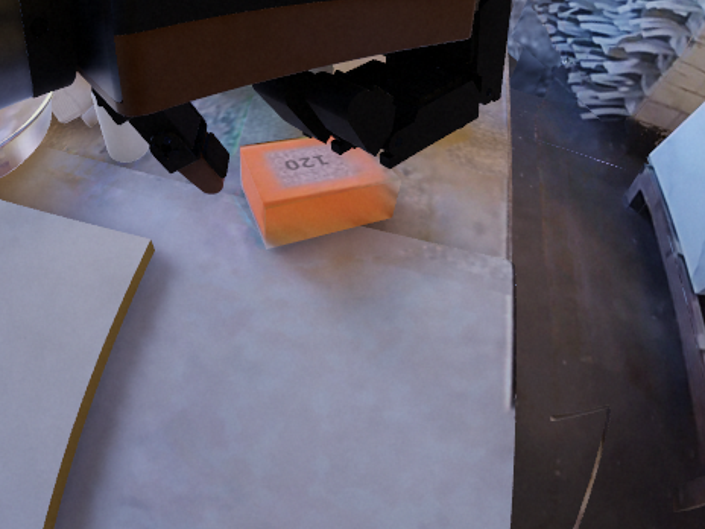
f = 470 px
<question>Estimate, in the real 3D scene, the distance from pixel column 44, row 60 to pixel column 82, row 251.</question>
<answer>8 inches</answer>
<question>How distant is pixel column 105, row 260 from pixel column 289, row 149?</question>
<answer>6 inches</answer>
<question>Distance of pixel column 265, row 236 from the lens?</question>
<answer>12 inches</answer>
<question>Which is the far one, pixel column 128, row 72 or pixel column 289, row 149?</question>
<answer>Pixel column 289, row 149</answer>
<question>For pixel column 82, row 251 and pixel column 44, row 60, whose distance to the camera is larger?</question>
<answer>Pixel column 82, row 251</answer>
